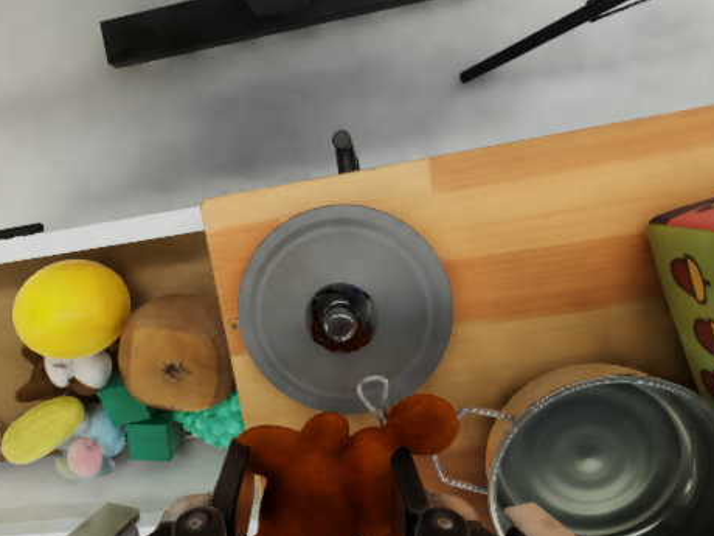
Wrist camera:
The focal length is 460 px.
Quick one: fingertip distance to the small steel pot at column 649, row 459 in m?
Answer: ~0.157 meters
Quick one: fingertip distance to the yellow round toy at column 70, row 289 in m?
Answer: ~0.192 meters
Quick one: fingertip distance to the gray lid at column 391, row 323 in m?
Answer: ~0.068 meters
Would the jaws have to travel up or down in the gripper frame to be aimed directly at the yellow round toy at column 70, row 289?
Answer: up
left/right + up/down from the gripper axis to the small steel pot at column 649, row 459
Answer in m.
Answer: right 0.148 meters, down 0.029 meters
